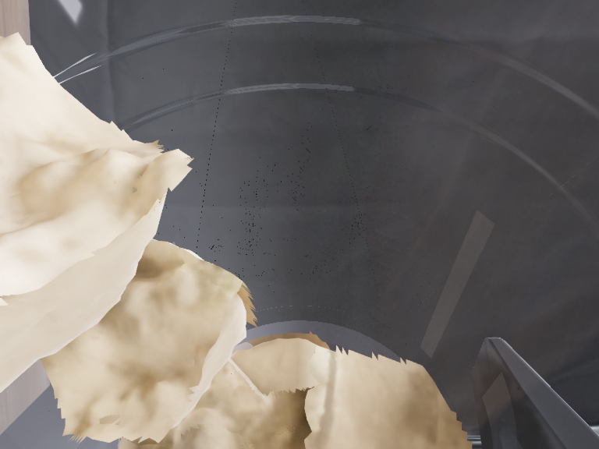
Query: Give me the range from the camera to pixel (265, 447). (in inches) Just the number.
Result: 3.9
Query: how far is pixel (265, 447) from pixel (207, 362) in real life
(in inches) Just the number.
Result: 1.5
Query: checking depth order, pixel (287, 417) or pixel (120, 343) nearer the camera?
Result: pixel (120, 343)
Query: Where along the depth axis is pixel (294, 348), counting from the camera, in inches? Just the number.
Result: 5.3
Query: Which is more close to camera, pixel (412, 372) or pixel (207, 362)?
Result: pixel (207, 362)
